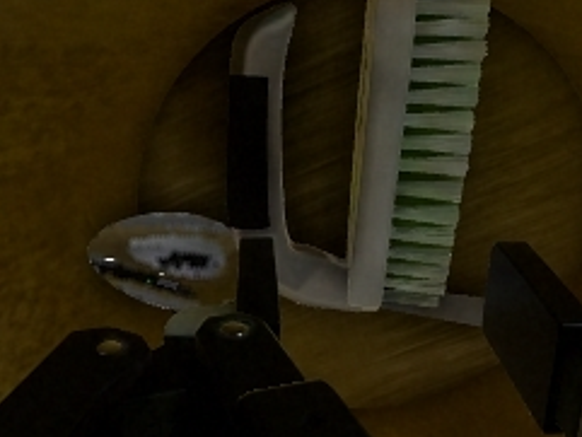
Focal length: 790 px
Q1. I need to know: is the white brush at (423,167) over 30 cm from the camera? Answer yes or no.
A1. no

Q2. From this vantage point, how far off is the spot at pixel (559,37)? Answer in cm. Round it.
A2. 24 cm

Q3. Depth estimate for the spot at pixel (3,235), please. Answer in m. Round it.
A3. 0.21 m

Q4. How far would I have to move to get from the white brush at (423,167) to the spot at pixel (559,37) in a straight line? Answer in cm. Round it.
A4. 6 cm

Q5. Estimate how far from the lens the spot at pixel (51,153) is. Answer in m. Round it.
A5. 0.21 m

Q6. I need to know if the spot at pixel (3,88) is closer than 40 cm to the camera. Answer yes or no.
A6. yes

